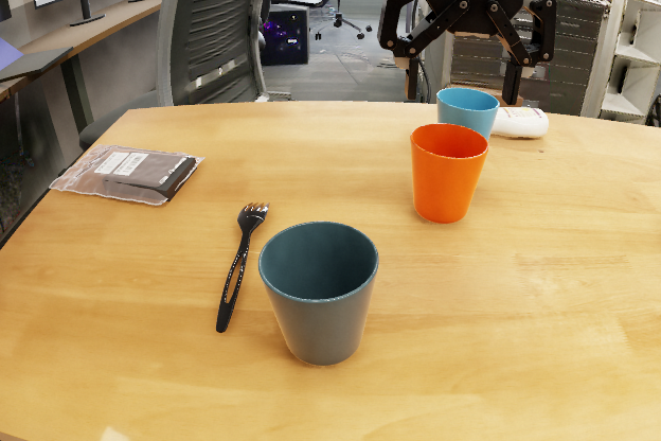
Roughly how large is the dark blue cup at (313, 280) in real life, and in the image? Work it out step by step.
Real size ≈ 9.8 cm
Opposite edges: (297, 357), (327, 221)
Size in pixels = √((327 − 297)² + (357 − 221)²) = 139 px
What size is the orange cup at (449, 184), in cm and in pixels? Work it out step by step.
Real size ≈ 10.3 cm
Opposite edges: (449, 124), (449, 223)
Size in pixels = 223 − 124 = 99 px
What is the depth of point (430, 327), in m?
0.341
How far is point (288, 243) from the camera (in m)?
0.303
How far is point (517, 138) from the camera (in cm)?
61.5
